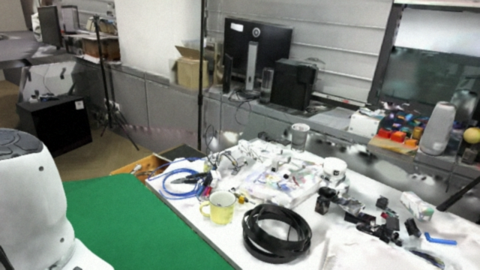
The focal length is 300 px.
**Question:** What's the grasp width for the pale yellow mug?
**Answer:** The pale yellow mug: about 0.11 m.

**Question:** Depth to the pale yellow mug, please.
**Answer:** Its depth is about 1.09 m.

